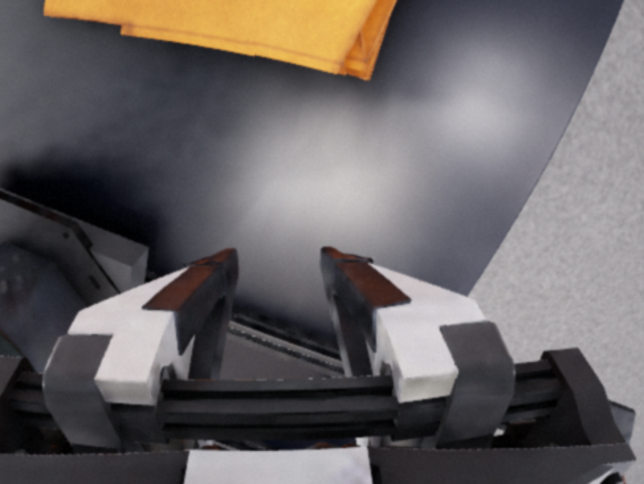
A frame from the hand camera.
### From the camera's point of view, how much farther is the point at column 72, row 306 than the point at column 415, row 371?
About 202 mm

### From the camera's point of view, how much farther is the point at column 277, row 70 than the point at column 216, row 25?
About 35 mm

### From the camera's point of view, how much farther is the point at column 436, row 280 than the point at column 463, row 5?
About 89 mm

